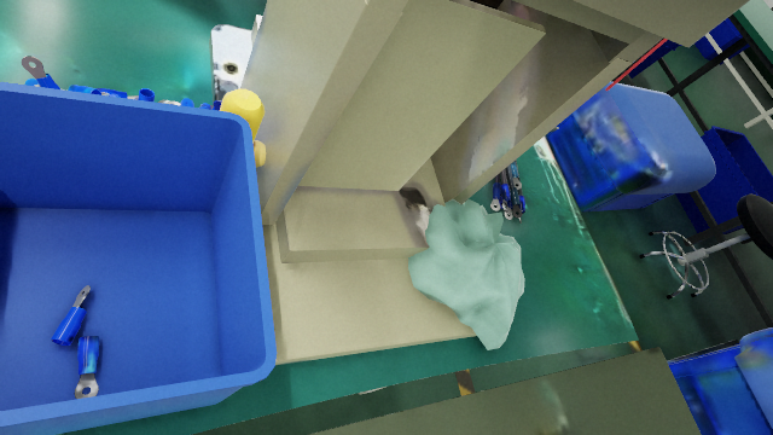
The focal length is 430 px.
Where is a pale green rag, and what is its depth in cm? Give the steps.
Pixel: (455, 230)
Opposite edges: (452, 309), (499, 212)
Size in the image = √((499 − 452)² + (309 − 212)²) = 108 px
True size ≈ 11.9 cm
Depth = focal length × true size ÷ size in the image = 430 × 11.9 ÷ 108 = 47.4 cm
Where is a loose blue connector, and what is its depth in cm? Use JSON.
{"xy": [92, 346], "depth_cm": 30.4}
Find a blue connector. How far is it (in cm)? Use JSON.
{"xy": [45, 80], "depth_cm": 35.7}
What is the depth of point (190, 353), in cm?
34.0
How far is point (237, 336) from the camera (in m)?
0.298
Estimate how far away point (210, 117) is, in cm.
29.5
